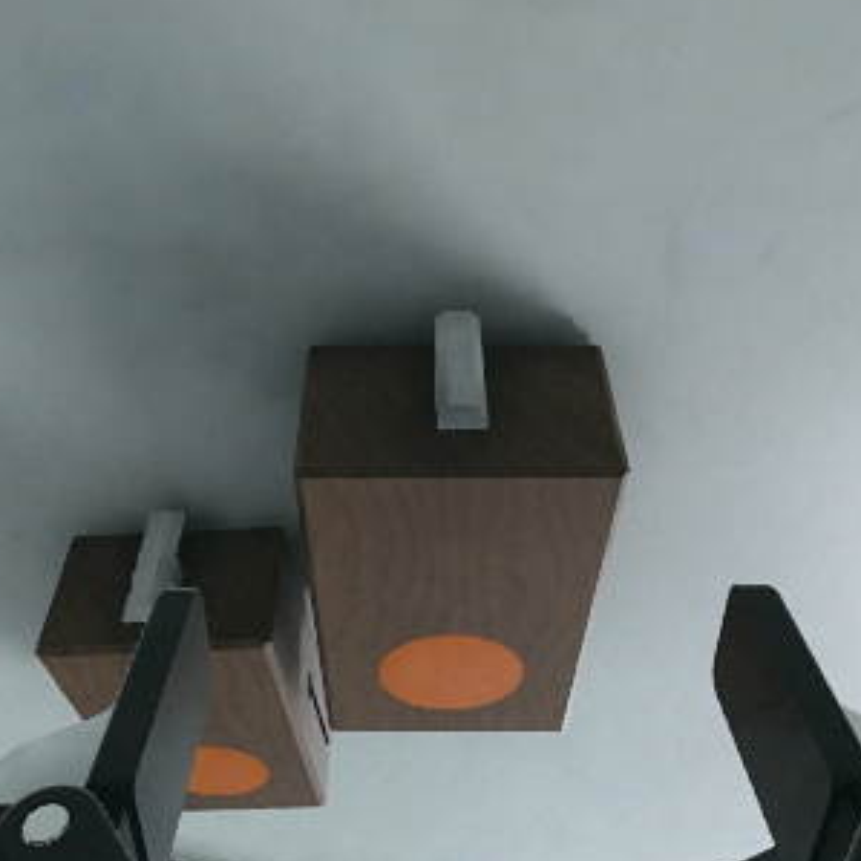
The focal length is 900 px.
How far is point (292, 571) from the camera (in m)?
0.215
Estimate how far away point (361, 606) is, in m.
0.174
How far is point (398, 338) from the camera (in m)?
0.171
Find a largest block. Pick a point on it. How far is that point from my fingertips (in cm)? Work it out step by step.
Where the fingertips would meet: at (460, 585), depth ~ 15.3 cm
Largest block: at (427, 597), depth ~ 17.2 cm
Forward = object depth - fingertip depth = 17.2 - 15.3 = 1.9 cm
Right of the fingertips ~ -0.5 cm
Down from the fingertips ~ 0.6 cm
Straight-line distance = sqrt(forward**2 + right**2 + down**2) = sqrt(1.9**2 + (-0.5)**2 + 0.6**2) = 2.1 cm
